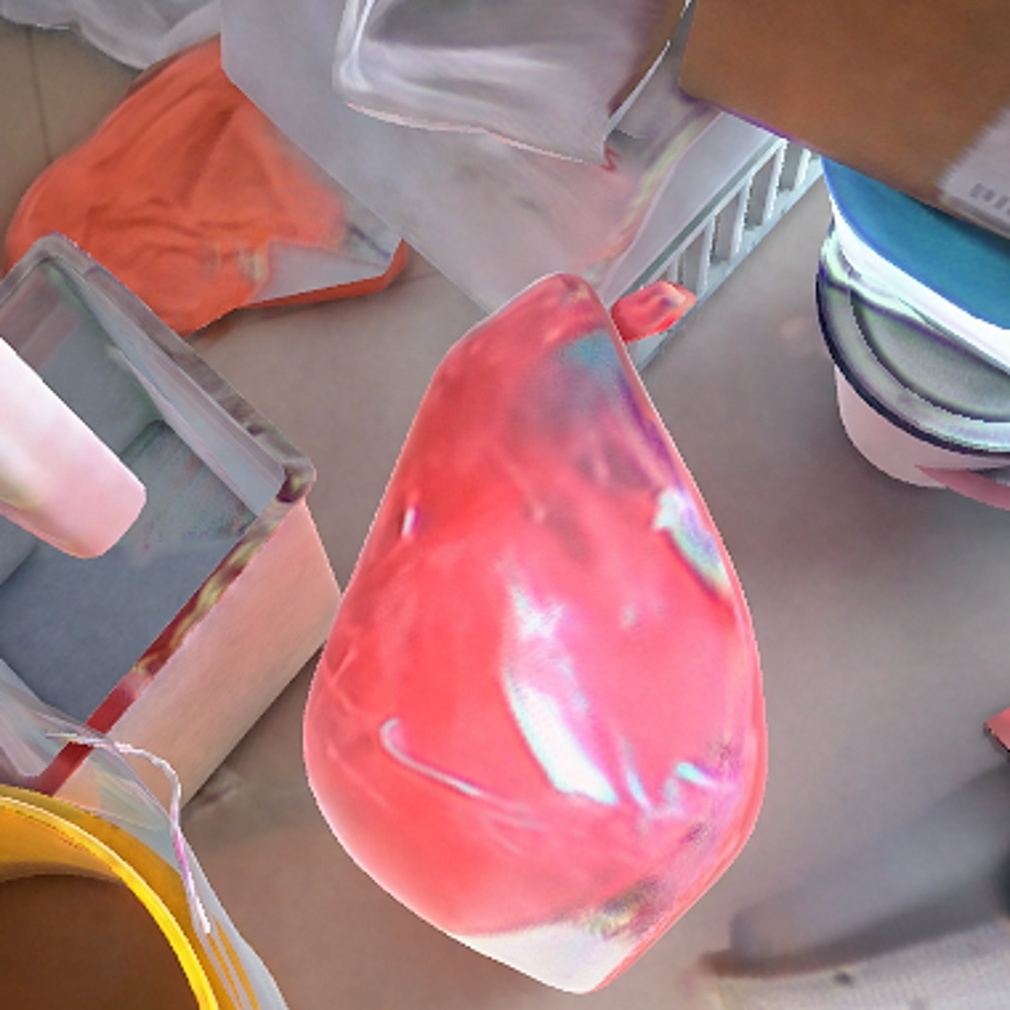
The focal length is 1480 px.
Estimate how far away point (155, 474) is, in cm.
92.0
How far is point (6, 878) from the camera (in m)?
0.738
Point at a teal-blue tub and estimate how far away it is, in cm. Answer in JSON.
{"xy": [995, 317], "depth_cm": 60.4}
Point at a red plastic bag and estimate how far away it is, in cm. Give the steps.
Location: (522, 657)
Opposite edges: (367, 536), (762, 694)
Apparent size = sqrt((762 - 367)**2 + (694 - 536)**2) = 425 px
Actual size ~ 17.7 cm
Distance = focal length * actual size / apparent size = 1480 * 17.7 / 425 = 61.6 cm
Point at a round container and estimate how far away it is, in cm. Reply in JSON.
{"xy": [912, 445], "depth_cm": 73.4}
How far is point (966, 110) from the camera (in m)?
0.552
